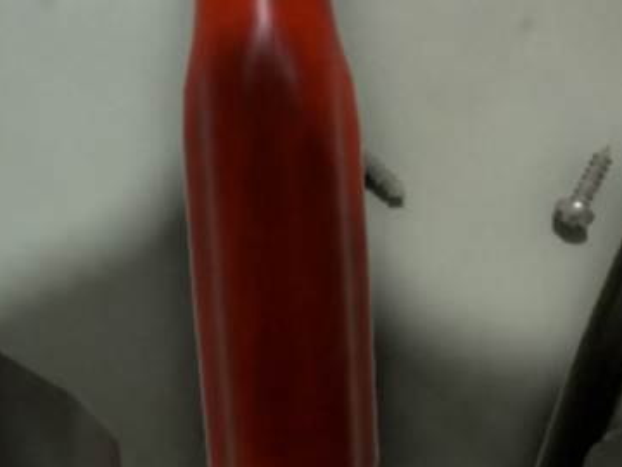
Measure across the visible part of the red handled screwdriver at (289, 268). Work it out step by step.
Actual span ≈ 2.8 cm
Edges: (191, 275), (369, 264)
Span in the image = √((369 − 191)² + (275 − 264)²) = 178 px
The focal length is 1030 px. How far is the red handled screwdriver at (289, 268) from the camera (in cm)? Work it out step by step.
Depth = focal length × actual span ÷ span in the image = 1030 × 2.8 ÷ 178 = 16.2 cm
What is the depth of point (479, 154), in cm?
17.6
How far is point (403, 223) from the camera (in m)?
0.176
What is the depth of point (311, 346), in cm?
15.1
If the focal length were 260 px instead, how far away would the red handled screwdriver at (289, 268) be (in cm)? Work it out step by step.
Depth = focal length × actual span ÷ span in the image = 260 × 2.8 ÷ 178 = 4.1 cm
